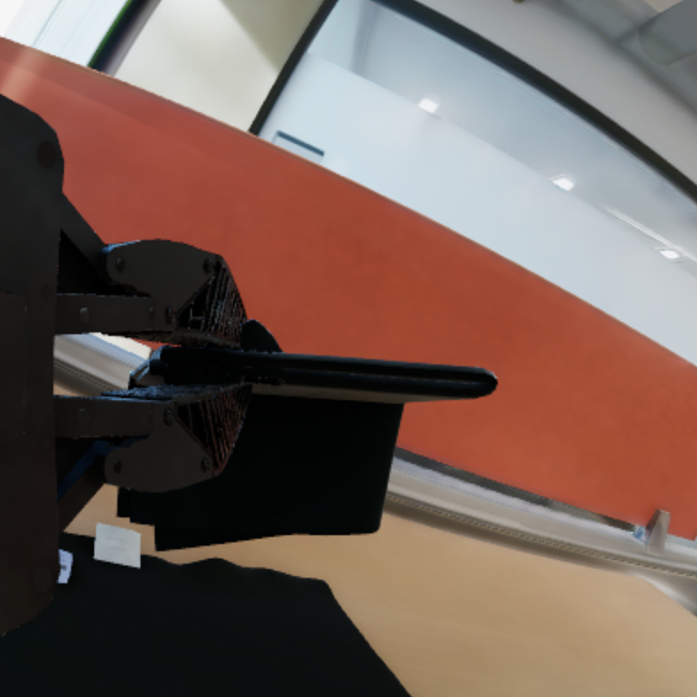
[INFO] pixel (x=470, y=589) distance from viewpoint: 52.2 centimetres
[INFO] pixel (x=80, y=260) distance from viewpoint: 11.0 centimetres
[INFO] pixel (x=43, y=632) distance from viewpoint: 22.7 centimetres
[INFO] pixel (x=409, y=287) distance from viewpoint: 70.2 centimetres
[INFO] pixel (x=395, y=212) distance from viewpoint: 68.7 centimetres
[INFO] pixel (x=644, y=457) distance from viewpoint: 79.5 centimetres
